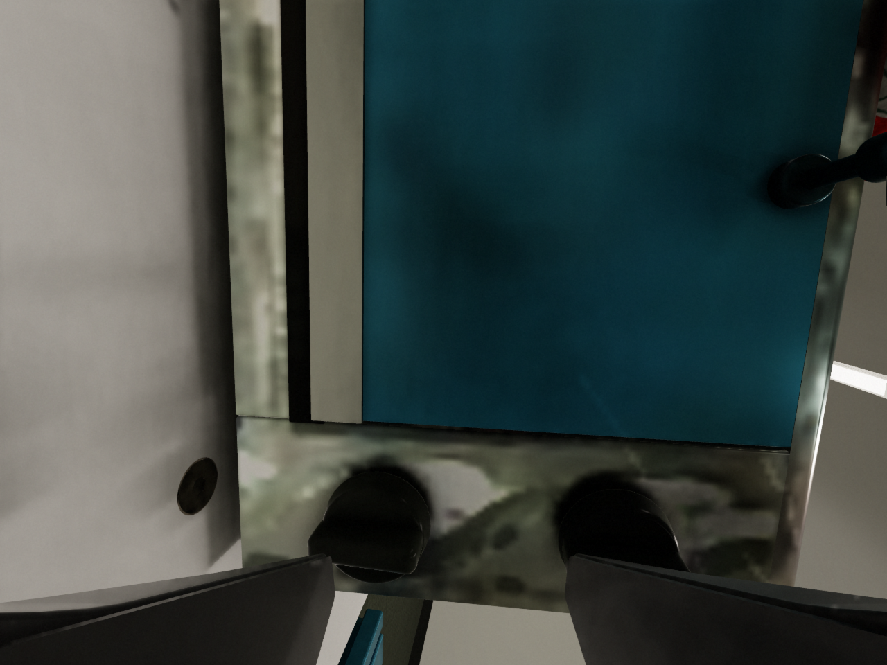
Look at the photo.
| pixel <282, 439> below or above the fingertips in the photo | above |
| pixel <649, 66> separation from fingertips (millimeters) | 144 |
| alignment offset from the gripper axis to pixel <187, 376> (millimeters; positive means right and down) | -89, -22 |
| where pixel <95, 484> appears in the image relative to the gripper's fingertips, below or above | above |
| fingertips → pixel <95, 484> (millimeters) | 98 |
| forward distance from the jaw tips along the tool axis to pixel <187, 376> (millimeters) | 59 |
